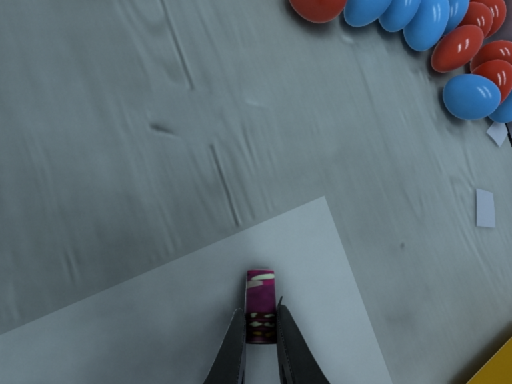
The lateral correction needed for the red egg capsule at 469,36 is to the right.
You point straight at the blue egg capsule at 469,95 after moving 16.0 cm right and 9.6 cm up.
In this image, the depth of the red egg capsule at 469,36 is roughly 15.4 cm.
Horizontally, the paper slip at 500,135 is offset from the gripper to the right.
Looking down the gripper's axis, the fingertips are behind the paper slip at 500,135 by 13.0 cm.
